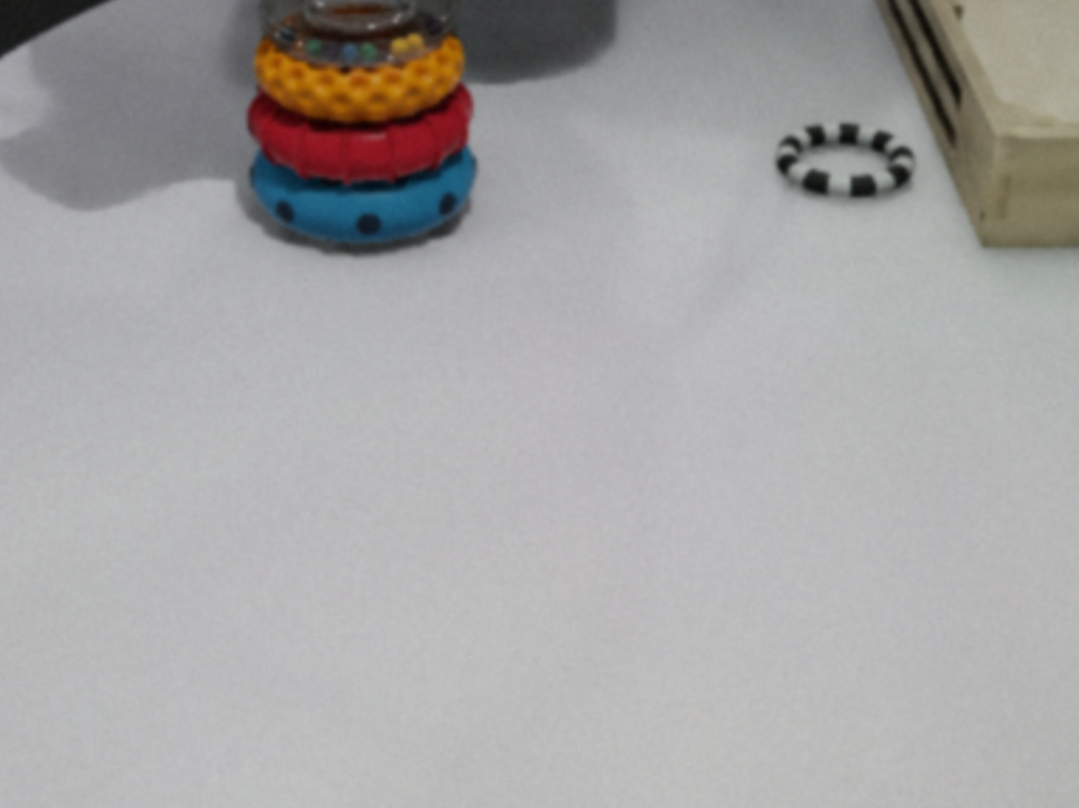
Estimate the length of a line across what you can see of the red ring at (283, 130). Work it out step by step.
Physical size ≈ 9.1 cm
Edges: (250, 135), (467, 132)
Apparent size = √((467 − 250)² + (135 − 132)²) = 217 px
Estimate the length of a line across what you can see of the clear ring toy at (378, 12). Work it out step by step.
Physical size ≈ 8.2 cm
Edges: (259, 17), (458, 10)
Apparent size = √((458 − 259)² + (17 − 10)²) = 199 px
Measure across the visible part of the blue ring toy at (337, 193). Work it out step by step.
Physical size ≈ 9.1 cm
Edges: (256, 195), (469, 192)
Apparent size = √((469 − 256)² + (195 − 192)²) = 213 px
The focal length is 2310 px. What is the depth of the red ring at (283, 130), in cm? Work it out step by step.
Distance from the camera = focal length × physical size / apparent size = 2310 × 9.1 / 217 = 96.9 cm
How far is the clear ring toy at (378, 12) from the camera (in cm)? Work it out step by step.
Distance from the camera = focal length × physical size / apparent size = 2310 × 8.2 / 199 = 95.2 cm
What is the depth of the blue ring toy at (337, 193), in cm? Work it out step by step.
Distance from the camera = focal length × physical size / apparent size = 2310 × 9.1 / 213 = 98.7 cm
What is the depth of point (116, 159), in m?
1.049
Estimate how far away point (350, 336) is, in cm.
91.1
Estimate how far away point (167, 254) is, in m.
0.971
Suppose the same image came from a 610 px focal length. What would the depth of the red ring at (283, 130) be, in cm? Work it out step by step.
Distance from the camera = focal length × physical size / apparent size = 610 × 9.1 / 217 = 25.6 cm
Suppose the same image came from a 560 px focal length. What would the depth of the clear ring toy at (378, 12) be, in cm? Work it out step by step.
Distance from the camera = focal length × physical size / apparent size = 560 × 8.2 / 199 = 23.1 cm
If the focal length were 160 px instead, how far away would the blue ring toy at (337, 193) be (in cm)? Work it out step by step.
Distance from the camera = focal length × physical size / apparent size = 160 × 9.1 / 213 = 6.8 cm
